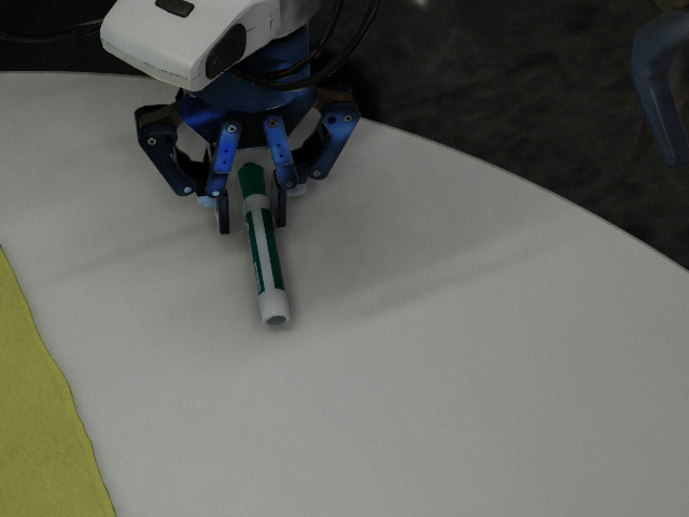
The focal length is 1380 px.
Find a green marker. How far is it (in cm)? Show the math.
Pixel: (257, 227)
Endpoints: (251, 262), (279, 257)
Size in the image = sqrt((279 - 251)**2 + (262 - 257)**2) = 28 px
Physical size ~ 1.8 cm
Distance = focal length * physical size / size in the image = 1380 * 1.8 / 28 = 88.7 cm
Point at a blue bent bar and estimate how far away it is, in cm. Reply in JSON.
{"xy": [660, 51], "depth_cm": 117.3}
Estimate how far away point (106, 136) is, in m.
0.956
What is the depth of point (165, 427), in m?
0.846
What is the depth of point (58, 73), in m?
0.982
